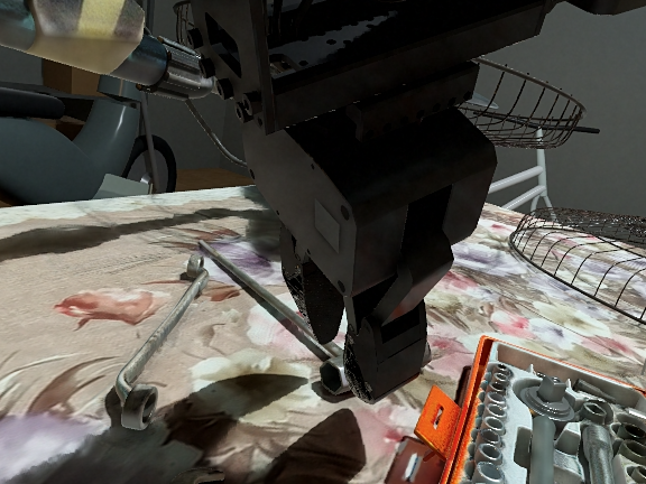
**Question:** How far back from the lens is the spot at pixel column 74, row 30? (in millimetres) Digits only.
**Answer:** 307

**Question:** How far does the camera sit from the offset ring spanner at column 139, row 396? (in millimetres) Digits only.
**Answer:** 238

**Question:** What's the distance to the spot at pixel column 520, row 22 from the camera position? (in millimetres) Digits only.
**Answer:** 150

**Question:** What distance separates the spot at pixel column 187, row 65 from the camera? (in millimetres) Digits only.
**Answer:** 396

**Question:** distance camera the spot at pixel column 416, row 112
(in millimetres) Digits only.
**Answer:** 147

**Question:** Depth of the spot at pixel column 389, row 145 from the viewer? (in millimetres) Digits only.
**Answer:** 153

